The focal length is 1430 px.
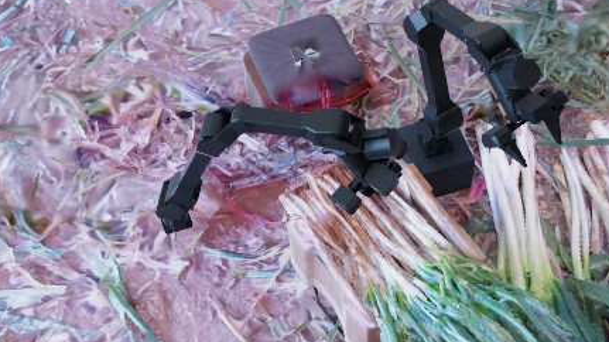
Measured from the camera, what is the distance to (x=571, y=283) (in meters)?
3.144

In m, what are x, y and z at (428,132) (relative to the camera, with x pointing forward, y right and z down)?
(3.171, 0.276, -0.086)

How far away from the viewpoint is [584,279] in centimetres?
314.9

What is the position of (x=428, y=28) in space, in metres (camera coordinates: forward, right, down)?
(3.004, 0.261, -0.298)

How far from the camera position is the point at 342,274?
2.898 m

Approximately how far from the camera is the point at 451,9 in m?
2.900

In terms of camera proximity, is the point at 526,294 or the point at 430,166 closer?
the point at 526,294

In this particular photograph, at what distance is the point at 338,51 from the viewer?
338.2 cm

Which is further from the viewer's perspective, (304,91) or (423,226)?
(304,91)

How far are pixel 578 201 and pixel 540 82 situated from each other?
0.310 m

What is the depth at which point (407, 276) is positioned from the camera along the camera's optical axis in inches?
114.88

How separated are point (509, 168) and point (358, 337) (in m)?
0.647

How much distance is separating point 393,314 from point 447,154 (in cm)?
55.9

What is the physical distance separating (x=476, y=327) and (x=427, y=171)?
22.50 inches

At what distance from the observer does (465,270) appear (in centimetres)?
287.8

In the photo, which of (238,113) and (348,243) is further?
(348,243)

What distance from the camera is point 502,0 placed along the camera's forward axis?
3.661 meters
